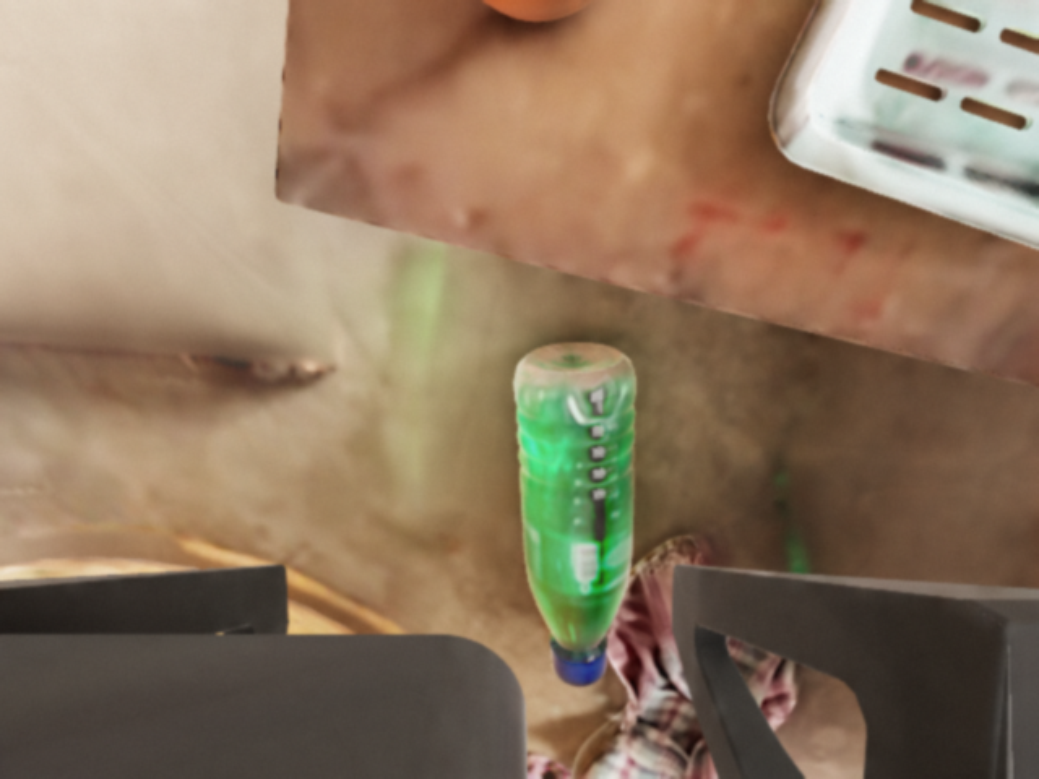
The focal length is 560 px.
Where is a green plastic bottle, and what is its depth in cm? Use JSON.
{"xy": [596, 391], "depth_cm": 22.3}
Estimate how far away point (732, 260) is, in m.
0.176
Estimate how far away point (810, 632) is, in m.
0.065
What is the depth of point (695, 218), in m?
0.173
